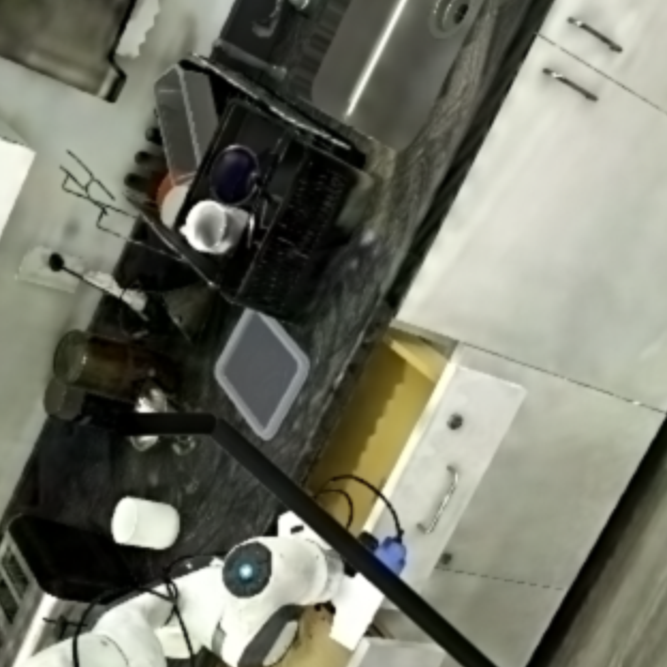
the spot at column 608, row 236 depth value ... 2.01 m
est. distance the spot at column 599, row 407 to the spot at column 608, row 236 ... 0.34 m
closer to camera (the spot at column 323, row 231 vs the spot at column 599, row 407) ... the spot at column 323, row 231
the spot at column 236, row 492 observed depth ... 1.97 m
